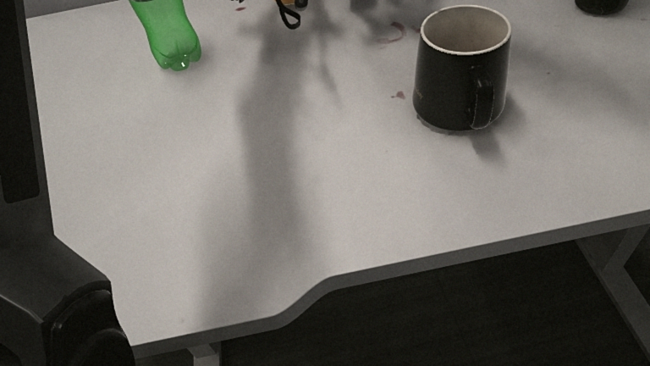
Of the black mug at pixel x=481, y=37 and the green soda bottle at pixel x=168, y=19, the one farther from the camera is the green soda bottle.
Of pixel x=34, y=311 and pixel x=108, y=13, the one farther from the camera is pixel x=108, y=13.
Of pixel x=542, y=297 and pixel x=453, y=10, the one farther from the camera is pixel x=542, y=297.
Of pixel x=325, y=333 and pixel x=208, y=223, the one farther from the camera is pixel x=325, y=333.
